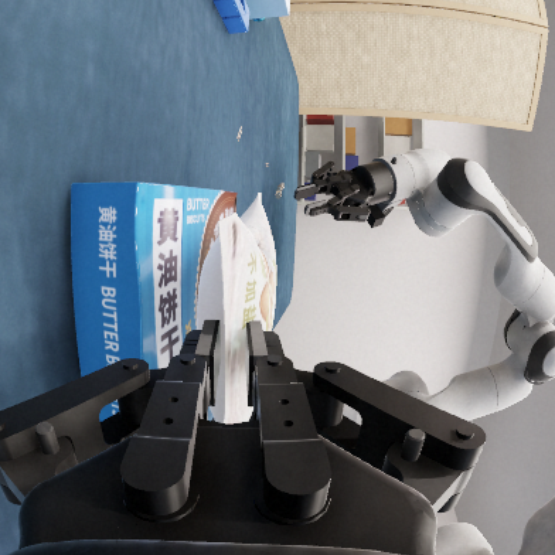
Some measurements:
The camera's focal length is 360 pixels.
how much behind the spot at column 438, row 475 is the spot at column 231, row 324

About 2.7 inches

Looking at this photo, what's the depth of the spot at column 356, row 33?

About 41.3 inches

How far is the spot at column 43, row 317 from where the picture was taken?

About 5.8 inches

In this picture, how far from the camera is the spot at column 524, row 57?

About 37.8 inches

